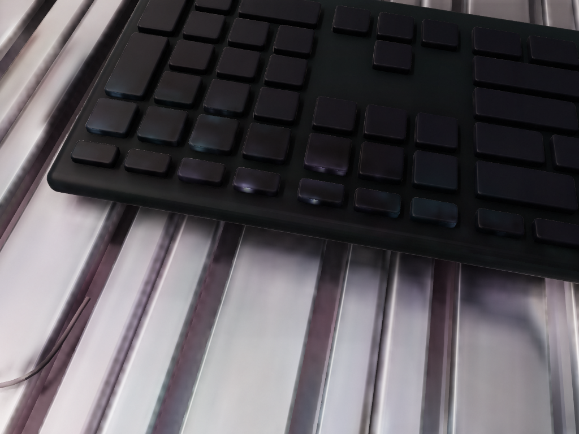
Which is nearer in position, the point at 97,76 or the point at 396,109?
the point at 396,109

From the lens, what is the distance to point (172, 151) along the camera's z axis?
0.198m

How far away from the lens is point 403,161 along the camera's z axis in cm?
19.7

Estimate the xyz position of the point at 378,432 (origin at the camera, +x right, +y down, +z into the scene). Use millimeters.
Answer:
(27, 65, 165)

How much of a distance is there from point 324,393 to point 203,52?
14.0 centimetres

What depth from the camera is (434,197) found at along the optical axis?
0.193 meters

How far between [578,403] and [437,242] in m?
0.067

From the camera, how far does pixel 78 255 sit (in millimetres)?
192

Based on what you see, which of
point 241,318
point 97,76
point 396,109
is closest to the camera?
point 241,318

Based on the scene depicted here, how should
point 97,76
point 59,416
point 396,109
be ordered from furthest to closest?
1. point 97,76
2. point 396,109
3. point 59,416

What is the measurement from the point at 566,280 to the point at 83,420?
0.160 m

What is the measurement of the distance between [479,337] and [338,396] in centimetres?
5.3

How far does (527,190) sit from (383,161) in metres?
0.051

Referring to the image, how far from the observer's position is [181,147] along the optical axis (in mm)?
199

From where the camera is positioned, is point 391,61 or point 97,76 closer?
point 391,61

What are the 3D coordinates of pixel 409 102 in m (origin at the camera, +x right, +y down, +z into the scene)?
(0.048, -0.046, 0.218)

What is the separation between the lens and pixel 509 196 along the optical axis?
0.626 ft

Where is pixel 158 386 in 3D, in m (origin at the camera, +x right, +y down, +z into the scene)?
(-0.040, 0.052, 0.169)

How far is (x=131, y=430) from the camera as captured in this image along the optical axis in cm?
16.1

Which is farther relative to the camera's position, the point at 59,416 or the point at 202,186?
the point at 202,186

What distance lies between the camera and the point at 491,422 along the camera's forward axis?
0.168 m

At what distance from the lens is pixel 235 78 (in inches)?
8.60

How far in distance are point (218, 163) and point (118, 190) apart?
0.036m
